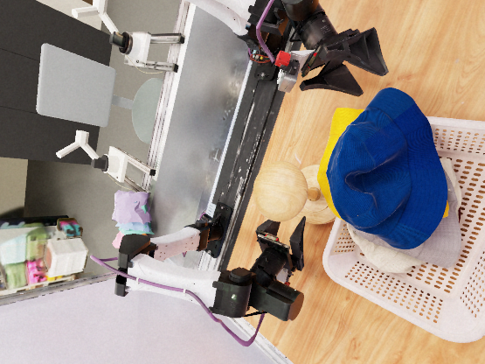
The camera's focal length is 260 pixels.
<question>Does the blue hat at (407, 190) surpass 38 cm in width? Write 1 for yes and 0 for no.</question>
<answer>0</answer>
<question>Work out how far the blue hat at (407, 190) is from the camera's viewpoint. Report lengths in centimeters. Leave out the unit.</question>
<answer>44.1</answer>
